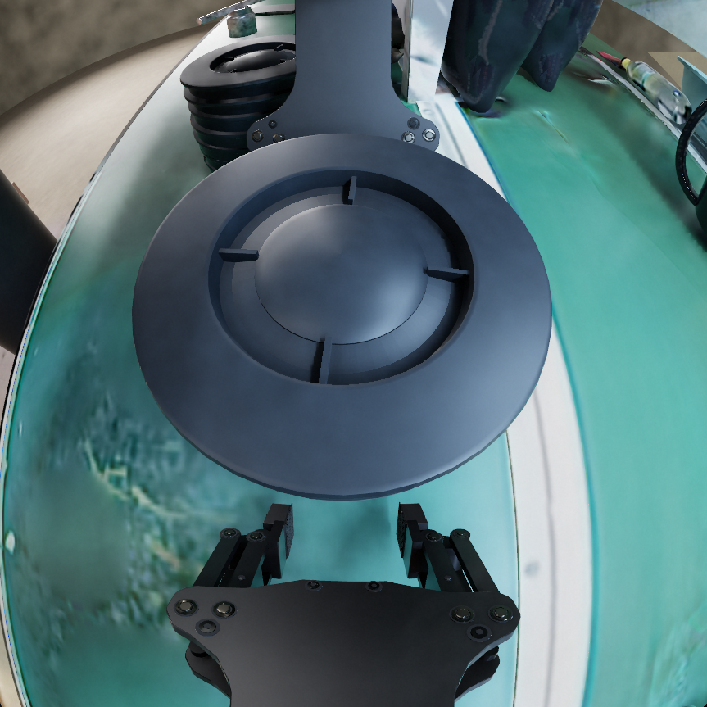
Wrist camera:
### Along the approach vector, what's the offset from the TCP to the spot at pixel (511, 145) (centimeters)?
about 16 cm

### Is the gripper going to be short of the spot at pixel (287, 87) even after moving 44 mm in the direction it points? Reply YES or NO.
YES

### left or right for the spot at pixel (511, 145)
right

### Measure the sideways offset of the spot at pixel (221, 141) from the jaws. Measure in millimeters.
left by 86 mm

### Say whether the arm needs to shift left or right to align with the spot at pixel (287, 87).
left

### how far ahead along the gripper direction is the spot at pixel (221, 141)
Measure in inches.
about 3 in

